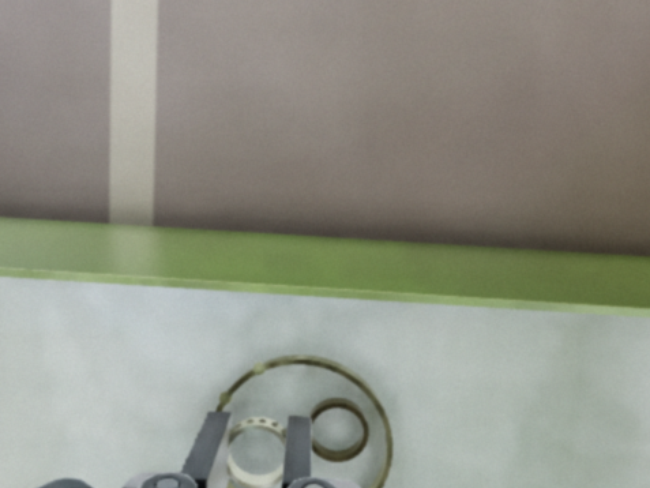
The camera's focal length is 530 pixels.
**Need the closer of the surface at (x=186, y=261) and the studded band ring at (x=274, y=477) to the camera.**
The surface at (x=186, y=261).

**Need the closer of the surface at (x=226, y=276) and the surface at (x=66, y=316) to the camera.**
The surface at (x=226, y=276).

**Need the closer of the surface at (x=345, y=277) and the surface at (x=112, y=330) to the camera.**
The surface at (x=345, y=277).

